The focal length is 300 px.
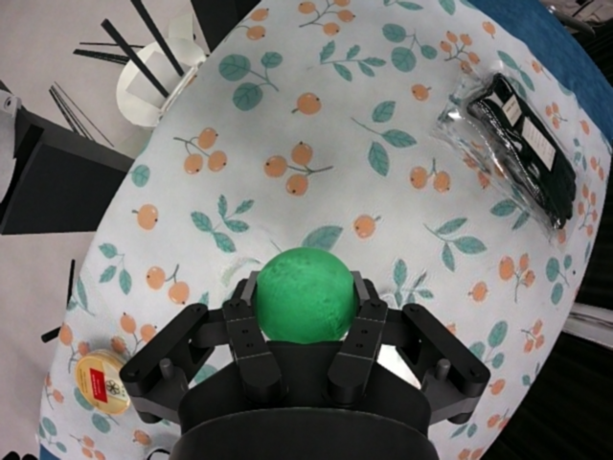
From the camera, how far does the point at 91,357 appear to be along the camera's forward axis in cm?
23.5

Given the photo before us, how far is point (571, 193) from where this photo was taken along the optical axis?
0.291 meters

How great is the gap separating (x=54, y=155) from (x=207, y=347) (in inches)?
14.13

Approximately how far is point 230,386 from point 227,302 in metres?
0.055

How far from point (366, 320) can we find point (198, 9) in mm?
679

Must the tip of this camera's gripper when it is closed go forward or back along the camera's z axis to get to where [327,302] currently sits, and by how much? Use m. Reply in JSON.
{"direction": "back", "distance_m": 0.035}

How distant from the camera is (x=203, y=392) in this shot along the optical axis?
0.084 meters

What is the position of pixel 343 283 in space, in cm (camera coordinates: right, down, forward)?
(1.9, 2.8, 15.3)

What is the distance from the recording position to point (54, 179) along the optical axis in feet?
1.018

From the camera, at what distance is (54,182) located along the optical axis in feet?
1.027

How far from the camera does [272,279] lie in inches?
5.98

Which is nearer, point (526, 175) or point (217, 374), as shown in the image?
point (217, 374)

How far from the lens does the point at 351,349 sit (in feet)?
0.325

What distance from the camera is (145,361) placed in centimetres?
9.3

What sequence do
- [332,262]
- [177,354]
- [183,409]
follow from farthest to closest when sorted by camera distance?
[332,262] → [177,354] → [183,409]

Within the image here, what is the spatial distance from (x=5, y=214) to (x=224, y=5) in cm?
50.1

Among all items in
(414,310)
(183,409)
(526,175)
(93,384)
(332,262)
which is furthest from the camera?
(526,175)

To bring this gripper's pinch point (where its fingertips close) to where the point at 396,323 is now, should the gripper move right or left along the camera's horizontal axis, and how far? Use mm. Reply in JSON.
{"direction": "right", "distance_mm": 42}

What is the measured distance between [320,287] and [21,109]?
41.7 centimetres

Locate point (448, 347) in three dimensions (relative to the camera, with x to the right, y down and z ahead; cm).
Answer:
(5.6, 4.6, 10.2)

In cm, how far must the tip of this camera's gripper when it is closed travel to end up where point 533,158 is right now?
30.5

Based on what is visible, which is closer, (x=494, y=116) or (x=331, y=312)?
(x=331, y=312)

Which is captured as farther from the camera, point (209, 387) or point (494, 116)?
point (494, 116)

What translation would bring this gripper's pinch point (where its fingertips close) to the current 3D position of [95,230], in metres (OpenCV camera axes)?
(-0.425, -0.034, 0.317)

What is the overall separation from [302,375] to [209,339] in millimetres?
59

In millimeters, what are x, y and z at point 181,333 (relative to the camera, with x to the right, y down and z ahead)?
(-52, 43, 113)

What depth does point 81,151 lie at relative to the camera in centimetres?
36.7
